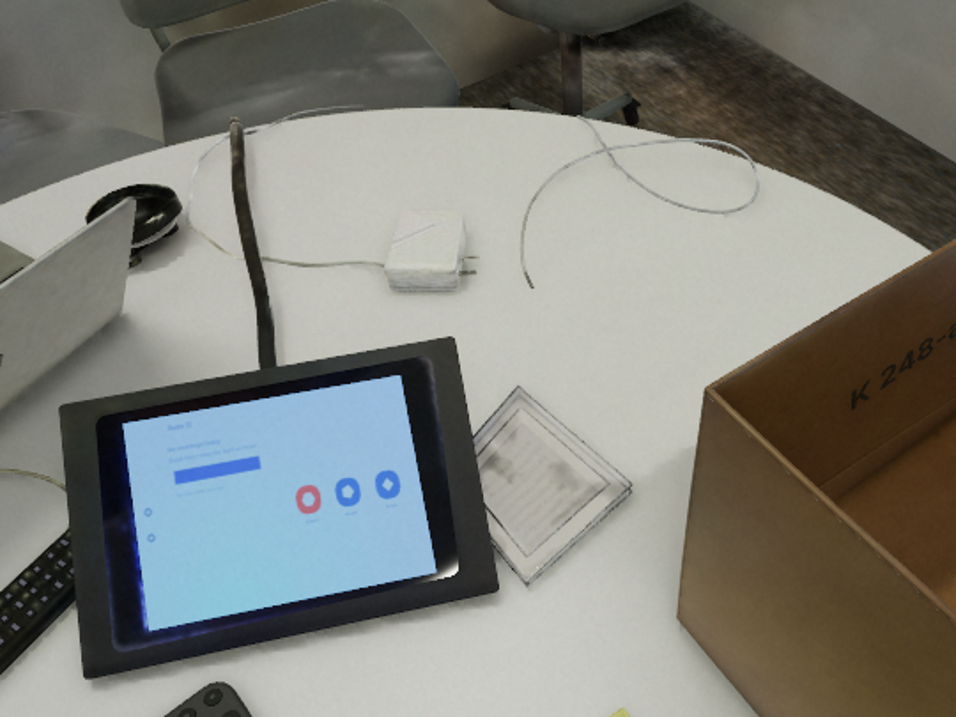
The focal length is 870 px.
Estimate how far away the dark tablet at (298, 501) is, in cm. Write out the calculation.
Real size ≈ 29.6 cm
Edge pixels: (71, 542), (477, 470)
Size in the image = sqrt((477 - 71)^2 + (542 - 470)^2) = 412 px
Distance from the camera = focal length * real size / size in the image = 870 * 29.6 / 412 = 62.5 cm
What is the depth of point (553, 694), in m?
0.612
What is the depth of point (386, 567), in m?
0.645
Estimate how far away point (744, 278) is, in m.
0.886
